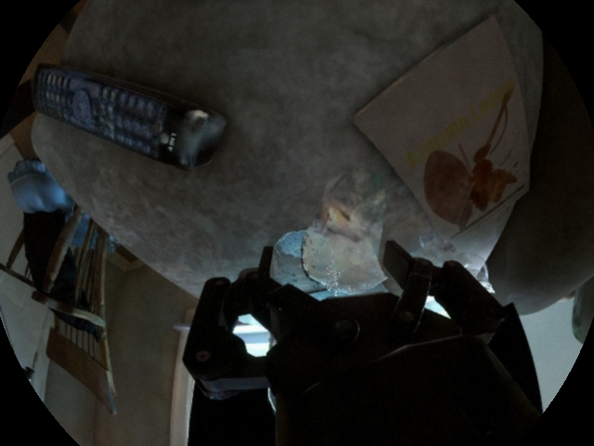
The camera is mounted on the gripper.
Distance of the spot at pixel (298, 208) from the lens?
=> 19.6 centimeters
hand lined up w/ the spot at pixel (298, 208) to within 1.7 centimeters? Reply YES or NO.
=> NO
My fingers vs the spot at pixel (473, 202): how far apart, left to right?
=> 17.0 centimeters to the right
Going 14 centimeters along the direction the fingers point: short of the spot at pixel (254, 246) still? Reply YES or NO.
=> NO
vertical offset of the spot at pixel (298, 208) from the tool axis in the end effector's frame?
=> 2.4 centimeters up
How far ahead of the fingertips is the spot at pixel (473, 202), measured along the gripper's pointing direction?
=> 1.5 centimeters
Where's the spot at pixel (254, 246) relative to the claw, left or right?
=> Left
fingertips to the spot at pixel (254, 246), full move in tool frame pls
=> 7.1 centimeters to the left, 2.7 centimeters down and 6.4 centimeters forward
